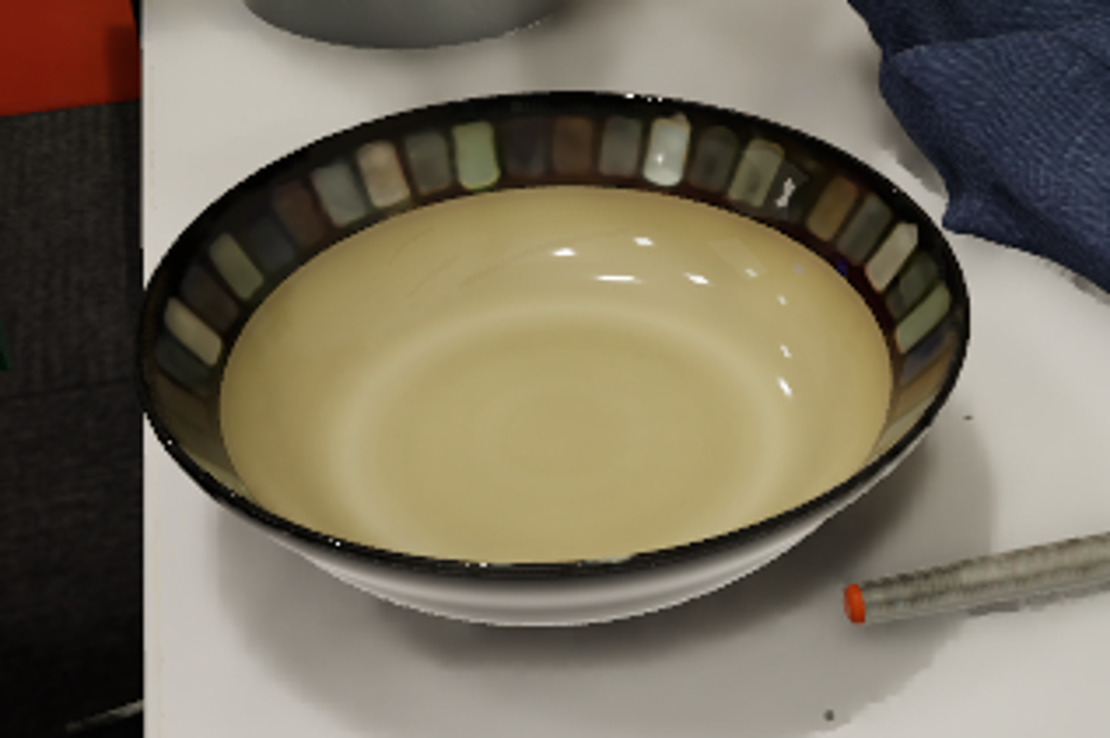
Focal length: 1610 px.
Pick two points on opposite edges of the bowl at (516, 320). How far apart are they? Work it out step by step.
Actual size ≈ 19.8 cm
Edge pixels: (129, 358), (966, 358)
Size in the image = 966 - 129 = 837 px
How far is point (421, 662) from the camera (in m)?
0.372
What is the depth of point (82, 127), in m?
1.996
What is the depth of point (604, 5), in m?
0.673
